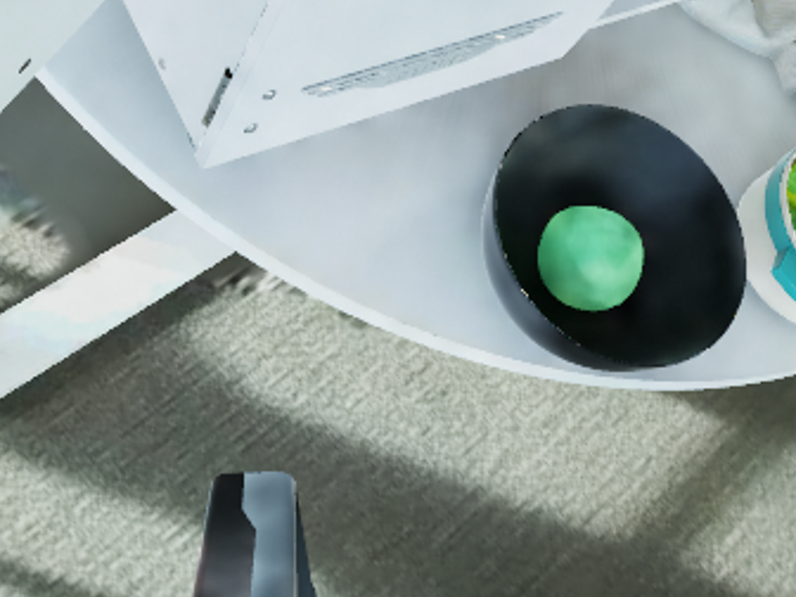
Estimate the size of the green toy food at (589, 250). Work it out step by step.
Physical span ≈ 6.2 cm
Edge pixels: (589, 206), (589, 310)
Span in pixels = 310 - 206 = 104 px
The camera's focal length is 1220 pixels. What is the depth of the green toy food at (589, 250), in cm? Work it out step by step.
Distance from the camera = focal length * physical span / span in pixels = 1220 * 6.2 / 104 = 72.7 cm
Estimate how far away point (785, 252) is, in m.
0.763
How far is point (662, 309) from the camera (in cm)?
77.2
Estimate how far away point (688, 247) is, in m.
0.774
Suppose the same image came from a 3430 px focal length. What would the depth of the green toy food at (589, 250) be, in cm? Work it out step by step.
Distance from the camera = focal length * physical span / span in pixels = 3430 * 6.2 / 104 = 204.5 cm
